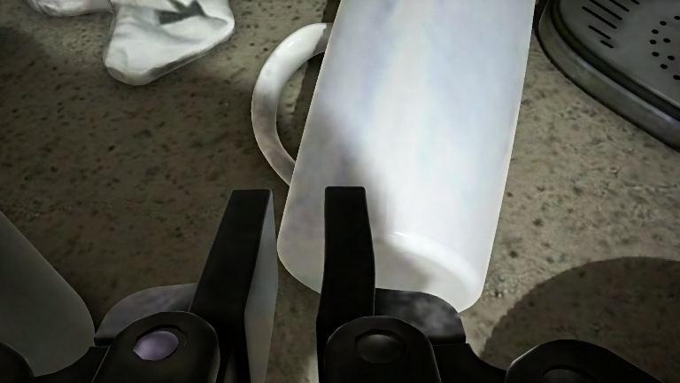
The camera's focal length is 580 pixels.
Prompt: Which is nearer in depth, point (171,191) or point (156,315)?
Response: Pretty sure it's point (156,315).

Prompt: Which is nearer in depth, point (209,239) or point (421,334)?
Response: Pretty sure it's point (421,334).

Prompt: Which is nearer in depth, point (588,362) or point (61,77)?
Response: Pretty sure it's point (588,362).

